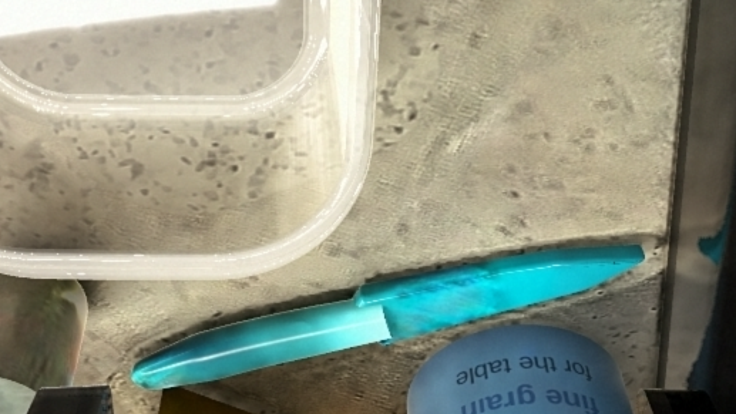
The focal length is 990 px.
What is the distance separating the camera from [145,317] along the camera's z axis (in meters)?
0.360

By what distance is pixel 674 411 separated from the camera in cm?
10.1

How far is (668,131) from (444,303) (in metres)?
0.095

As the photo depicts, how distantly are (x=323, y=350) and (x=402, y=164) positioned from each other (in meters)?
0.078

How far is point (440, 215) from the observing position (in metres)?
0.332

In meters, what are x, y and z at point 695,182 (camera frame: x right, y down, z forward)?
(0.098, -0.007, 0.296)

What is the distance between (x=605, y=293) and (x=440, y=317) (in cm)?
6.0

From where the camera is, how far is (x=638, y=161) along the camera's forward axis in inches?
12.57

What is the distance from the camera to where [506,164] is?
31.9 centimetres

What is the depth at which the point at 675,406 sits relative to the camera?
0.102m

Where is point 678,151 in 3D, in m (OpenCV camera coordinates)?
(0.099, -0.018, 0.319)

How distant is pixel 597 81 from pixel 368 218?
0.087m

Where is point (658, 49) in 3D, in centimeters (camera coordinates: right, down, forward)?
(8.6, -4.7, 29.3)

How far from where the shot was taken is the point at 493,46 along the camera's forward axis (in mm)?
291

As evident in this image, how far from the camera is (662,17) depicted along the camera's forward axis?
28.6 centimetres

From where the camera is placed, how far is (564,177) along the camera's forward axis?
323mm
